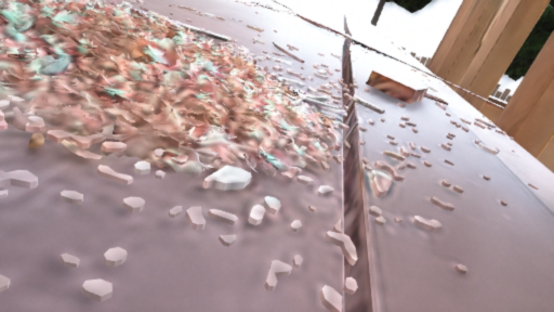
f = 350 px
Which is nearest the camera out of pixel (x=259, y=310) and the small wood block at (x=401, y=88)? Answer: Pixel (x=259, y=310)
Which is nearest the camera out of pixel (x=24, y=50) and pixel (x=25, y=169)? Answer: Pixel (x=25, y=169)
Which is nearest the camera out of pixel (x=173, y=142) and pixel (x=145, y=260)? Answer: Pixel (x=145, y=260)
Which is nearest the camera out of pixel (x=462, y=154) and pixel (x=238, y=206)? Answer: Pixel (x=238, y=206)
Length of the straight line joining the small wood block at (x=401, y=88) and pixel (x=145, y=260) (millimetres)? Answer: 235 millimeters
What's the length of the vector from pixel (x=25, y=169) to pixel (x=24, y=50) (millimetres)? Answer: 55 millimeters
